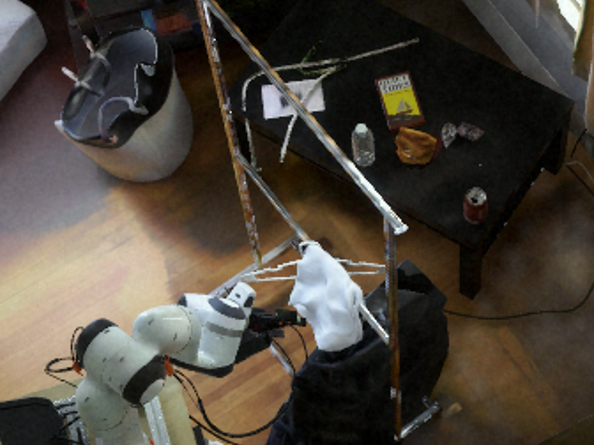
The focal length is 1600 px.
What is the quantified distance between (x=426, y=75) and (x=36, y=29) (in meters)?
1.392

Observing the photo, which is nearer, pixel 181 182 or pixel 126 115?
pixel 126 115

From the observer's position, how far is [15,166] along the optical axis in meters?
5.308

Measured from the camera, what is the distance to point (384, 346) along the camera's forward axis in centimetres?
422.3

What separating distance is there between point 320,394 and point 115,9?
5.303 feet

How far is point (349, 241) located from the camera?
16.685 feet

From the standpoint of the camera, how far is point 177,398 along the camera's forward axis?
163.61 inches

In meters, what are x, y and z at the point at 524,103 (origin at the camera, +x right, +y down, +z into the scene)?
(0.676, -0.355, 4.756)

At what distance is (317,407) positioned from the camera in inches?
170.25

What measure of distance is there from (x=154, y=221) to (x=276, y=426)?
938 mm

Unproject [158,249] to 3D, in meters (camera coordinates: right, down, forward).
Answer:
(-0.445, 0.088, 5.134)

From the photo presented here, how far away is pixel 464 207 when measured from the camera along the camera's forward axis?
462.9 cm

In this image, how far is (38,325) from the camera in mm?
5063

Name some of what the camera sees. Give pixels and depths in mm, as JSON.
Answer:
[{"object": "white cloth", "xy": [320, 290], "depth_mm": 4138}, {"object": "yellow book", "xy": [398, 115], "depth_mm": 4746}, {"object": "red soda can", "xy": [472, 214], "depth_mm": 4538}, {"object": "clothes hanging rack", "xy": [391, 263], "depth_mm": 3516}, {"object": "clear water bottle", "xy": [363, 143], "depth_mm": 4569}, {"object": "crumpled golden-brown wrapper", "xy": [423, 147], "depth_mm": 4618}]

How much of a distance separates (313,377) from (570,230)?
1.228 metres

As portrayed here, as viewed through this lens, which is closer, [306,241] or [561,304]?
[306,241]

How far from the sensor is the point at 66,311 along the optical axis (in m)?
5.075

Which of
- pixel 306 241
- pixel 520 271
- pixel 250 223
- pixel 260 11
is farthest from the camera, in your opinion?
pixel 260 11
